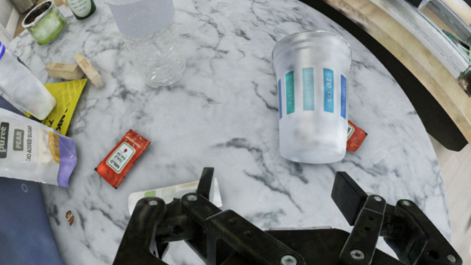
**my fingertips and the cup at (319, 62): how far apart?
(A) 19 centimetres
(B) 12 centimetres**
(B)

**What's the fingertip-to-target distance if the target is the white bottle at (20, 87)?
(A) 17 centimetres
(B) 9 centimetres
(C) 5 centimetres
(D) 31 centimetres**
(D)

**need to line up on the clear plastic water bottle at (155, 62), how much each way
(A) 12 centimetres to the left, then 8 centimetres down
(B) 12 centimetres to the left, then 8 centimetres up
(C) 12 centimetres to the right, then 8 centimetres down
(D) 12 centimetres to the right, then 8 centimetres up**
(B)

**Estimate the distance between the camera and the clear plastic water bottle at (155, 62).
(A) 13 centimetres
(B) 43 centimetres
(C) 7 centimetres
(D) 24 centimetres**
(D)

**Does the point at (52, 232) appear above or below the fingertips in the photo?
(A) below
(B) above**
(A)

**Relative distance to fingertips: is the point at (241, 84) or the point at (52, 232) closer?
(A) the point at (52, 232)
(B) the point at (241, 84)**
(B)

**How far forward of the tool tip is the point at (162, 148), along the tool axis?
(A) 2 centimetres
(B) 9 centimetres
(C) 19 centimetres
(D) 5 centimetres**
(B)

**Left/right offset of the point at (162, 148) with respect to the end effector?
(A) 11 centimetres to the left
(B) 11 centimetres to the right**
(A)

